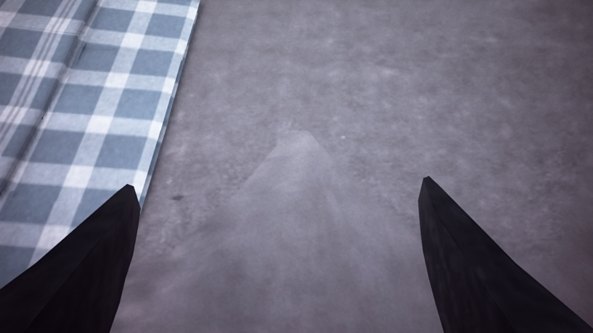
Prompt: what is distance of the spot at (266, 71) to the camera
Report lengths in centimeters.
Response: 34.5 centimeters.

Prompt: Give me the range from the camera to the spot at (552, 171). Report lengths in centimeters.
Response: 30.0 centimeters.

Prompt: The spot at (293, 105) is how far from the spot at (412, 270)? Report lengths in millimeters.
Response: 139 millimeters.

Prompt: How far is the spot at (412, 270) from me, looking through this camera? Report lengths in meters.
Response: 0.259 meters.

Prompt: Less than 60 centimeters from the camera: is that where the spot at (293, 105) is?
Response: Yes.

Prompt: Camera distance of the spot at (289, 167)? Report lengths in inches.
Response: 11.7 inches.

